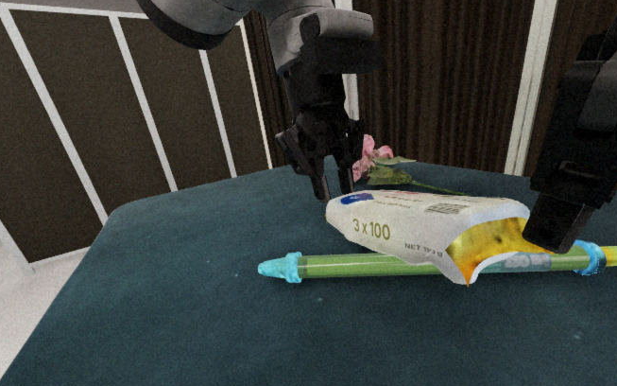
(1) Need depth of the pink artificial flowers at [365, 166] from the camera.
A) 93.3 inches
B) 31.9 inches
C) 54.6 inches
D) 18.7 inches
Solution: D
(2) Need depth of the point at [356, 55] from the camera.
A) 9.8 inches
B) 4.6 inches
Solution: A
(3) Need depth of the point at [355, 71] from the camera.
A) 19.5 inches
B) 10.7 inches
Solution: B
(4) Need depth of the point at [496, 207] from the camera.
A) 6.4 inches
B) 13.6 inches
Solution: A
(5) Need depth of the point at [158, 23] from the camera.
A) 11.1 inches
B) 6.8 inches
C) 4.2 inches
Solution: A
(6) Need depth of the point at [305, 91] from the camera.
A) 11.2 inches
B) 3.1 inches
C) 5.9 inches
D) 21.3 inches
Solution: A
(7) Depth to the point at [573, 156], please.
A) 1.7 inches
B) 3.3 inches
C) 0.9 inches
D) 6.3 inches
Solution: B
